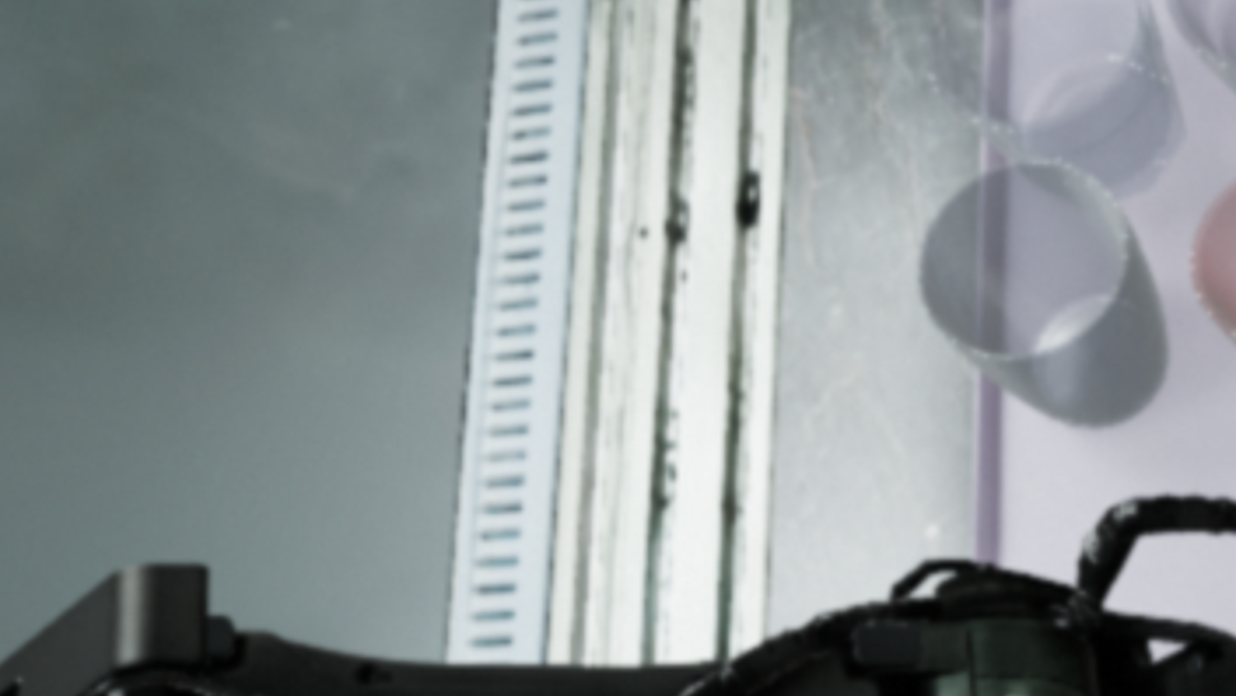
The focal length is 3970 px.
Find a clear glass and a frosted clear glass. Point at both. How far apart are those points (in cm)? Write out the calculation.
Clear glass: pixel (1090, 43), depth: about 151.9 cm
Frosted clear glass: pixel (1055, 288), depth: about 147.8 cm
Offset in the image plane: about 9.4 cm
Depth offset = 151.9 - 147.8 = 4.1 cm
Total distance = sqrt(offset in the image plane^2 + depth offset^2) = sqrt(9.4^2 + 4.1^2) = 10.3 cm
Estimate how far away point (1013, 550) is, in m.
1.457
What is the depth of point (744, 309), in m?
1.567
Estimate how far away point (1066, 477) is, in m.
1.461
